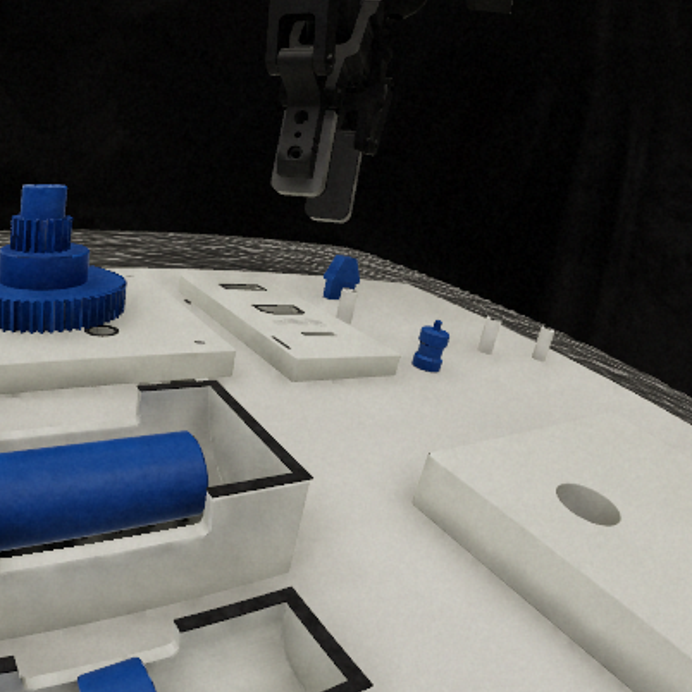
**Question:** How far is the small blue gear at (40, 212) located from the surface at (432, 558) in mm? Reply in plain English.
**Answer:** In the real scene, the small blue gear at (40, 212) and the surface at (432, 558) are separated by 155 millimetres, point to point.

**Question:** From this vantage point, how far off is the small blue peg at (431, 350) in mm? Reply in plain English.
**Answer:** The small blue peg at (431, 350) is at a depth of 211 millimetres.

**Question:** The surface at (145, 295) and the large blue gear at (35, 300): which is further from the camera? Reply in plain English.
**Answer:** Between the surface at (145, 295) and the large blue gear at (35, 300), the more distant from the lens is the surface at (145, 295).

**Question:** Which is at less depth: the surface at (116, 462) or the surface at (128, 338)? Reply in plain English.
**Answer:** Comparing the surface at (116, 462) with the surface at (128, 338), the nearer to the camera is the surface at (116, 462).

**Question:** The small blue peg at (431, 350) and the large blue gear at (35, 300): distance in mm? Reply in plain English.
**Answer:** Taking depth into account, the small blue peg at (431, 350) and the large blue gear at (35, 300) are 148 millimetres apart.

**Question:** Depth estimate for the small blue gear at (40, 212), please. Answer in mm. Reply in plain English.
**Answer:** Relative to the camera, the small blue gear at (40, 212) sits at a depth of 148 millimetres.

